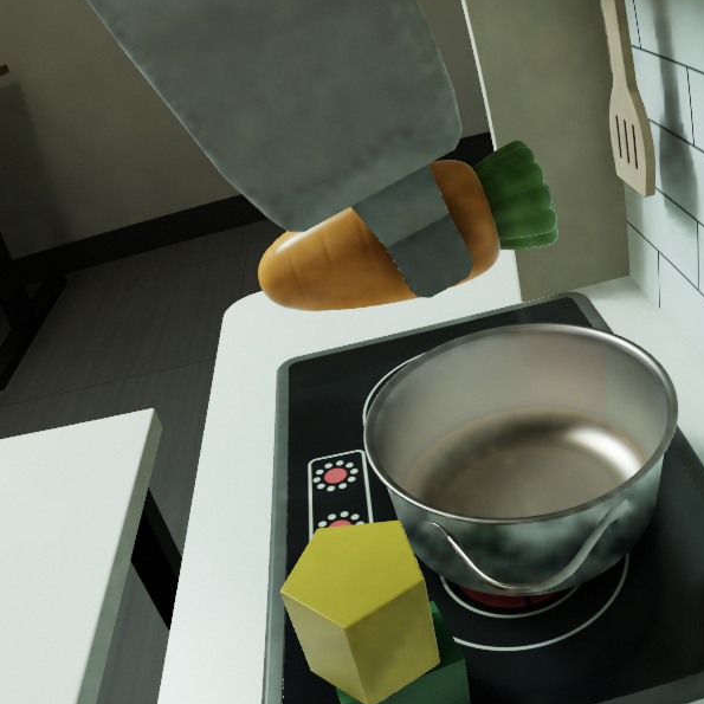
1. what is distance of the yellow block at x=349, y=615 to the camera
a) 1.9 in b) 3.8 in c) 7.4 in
c
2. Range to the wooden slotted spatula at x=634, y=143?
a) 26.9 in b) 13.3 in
b
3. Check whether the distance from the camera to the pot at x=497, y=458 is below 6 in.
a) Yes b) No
b
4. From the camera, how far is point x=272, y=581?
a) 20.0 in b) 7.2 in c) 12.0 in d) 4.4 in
c
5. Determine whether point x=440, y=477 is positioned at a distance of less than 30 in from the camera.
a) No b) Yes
b
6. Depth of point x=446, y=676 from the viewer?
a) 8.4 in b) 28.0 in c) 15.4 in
a
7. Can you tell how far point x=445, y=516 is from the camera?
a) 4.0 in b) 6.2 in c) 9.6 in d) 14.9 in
c
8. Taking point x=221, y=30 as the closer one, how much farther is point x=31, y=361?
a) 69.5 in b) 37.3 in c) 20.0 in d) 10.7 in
a
